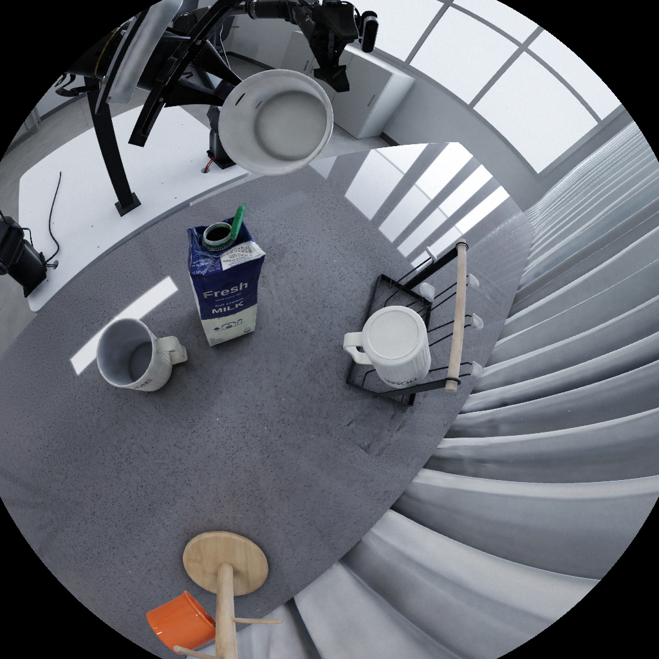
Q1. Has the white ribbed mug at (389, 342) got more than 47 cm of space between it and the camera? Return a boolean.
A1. false

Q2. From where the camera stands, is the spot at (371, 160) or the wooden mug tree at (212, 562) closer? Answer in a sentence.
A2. Measured from the camera, the closer of the spot at (371, 160) and the wooden mug tree at (212, 562) is the wooden mug tree at (212, 562).

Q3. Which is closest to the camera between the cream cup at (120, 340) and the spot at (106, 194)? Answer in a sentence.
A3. Between the cream cup at (120, 340) and the spot at (106, 194), the one more in the foreground is the cream cup at (120, 340).

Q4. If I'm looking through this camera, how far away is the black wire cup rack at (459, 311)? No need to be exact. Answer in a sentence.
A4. The z-distance from the camera to the black wire cup rack at (459, 311) is 30 cm.

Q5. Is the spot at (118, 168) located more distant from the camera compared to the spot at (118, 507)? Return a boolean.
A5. true

